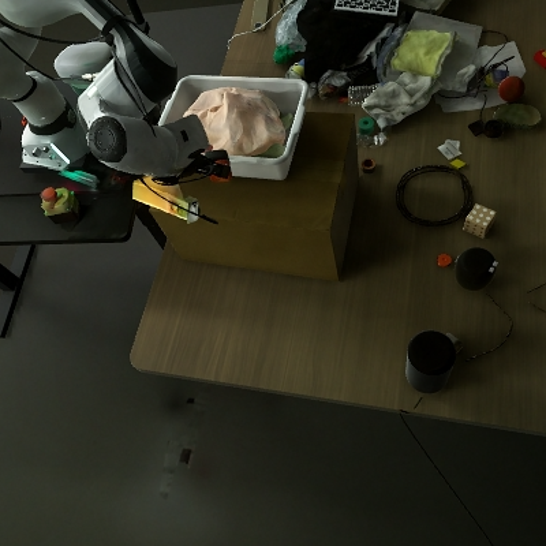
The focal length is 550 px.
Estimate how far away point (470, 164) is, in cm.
157.6
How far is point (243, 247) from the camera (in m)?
1.459
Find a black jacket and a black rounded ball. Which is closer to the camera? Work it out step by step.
Black jacket: pixel (328, 49), depth: about 176.7 cm
Black rounded ball: pixel (481, 266), depth: about 132.0 cm
Comparison: 132.0 < 176.7
Closer to the camera: black rounded ball
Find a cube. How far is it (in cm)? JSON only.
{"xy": [482, 223], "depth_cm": 142.2}
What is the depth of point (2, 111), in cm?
179.8
